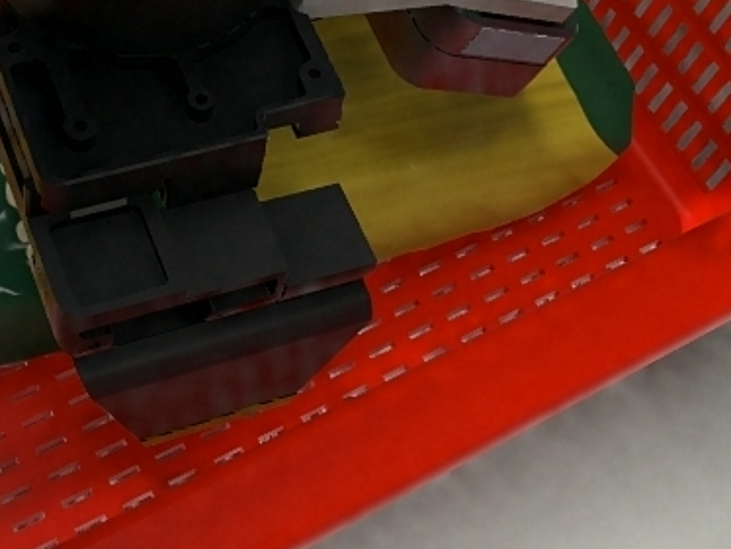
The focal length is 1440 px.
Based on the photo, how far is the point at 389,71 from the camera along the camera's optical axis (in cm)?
37.0

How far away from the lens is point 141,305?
0.26 m

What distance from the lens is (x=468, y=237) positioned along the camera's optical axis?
1.267 ft

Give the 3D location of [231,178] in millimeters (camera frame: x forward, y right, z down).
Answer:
(272, -25, -18)

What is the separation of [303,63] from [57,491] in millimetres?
123

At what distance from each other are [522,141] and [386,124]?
0.04 metres

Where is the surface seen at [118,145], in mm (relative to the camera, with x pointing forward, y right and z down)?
(261, -45, -23)

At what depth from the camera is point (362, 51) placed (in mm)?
372

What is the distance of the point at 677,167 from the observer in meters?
0.40

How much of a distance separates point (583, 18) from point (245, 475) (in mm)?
203

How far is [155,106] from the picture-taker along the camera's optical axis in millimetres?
267

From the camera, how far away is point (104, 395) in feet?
0.90

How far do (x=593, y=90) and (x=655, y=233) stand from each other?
45mm

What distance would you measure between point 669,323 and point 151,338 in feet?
0.32

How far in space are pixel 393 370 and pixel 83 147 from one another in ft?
0.43

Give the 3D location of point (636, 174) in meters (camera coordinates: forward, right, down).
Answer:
(0.404, 0.077, -0.028)

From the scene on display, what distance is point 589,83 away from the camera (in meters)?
0.38

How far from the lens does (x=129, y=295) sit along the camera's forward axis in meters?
0.26
